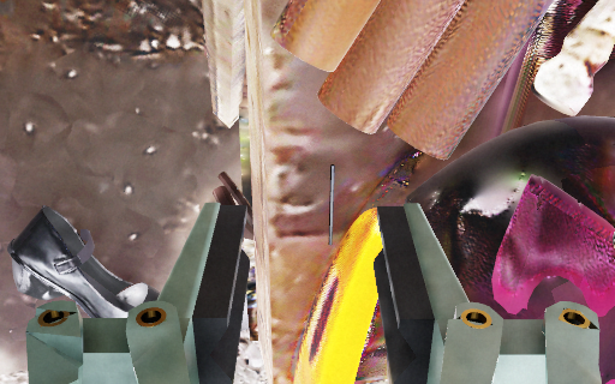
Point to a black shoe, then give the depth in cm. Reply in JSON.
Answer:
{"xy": [52, 264], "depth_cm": 63.4}

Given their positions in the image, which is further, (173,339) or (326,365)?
(326,365)

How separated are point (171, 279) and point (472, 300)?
0.104 m

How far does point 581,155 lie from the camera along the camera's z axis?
0.209 metres

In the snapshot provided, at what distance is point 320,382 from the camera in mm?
242

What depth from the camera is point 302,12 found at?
187mm

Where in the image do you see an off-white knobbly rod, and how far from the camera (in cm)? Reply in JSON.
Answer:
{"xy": [568, 83], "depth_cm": 22.0}

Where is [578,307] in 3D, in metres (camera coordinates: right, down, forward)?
(0.055, 0.024, 0.127)

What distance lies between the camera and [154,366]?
11.2cm

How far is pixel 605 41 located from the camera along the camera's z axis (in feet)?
0.725

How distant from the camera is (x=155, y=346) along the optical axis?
118 mm

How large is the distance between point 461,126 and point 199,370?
12.2 centimetres

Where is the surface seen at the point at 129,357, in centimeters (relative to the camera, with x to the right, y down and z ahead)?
(-3.5, 3.2, 12.3)

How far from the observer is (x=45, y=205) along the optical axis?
0.649m

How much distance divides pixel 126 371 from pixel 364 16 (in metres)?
0.124

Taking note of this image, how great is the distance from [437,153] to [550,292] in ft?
0.190

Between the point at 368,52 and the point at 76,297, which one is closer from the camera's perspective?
the point at 368,52

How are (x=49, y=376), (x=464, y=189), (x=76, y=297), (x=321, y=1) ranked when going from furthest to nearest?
1. (x=76, y=297)
2. (x=464, y=189)
3. (x=321, y=1)
4. (x=49, y=376)

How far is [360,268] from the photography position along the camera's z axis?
0.236 meters
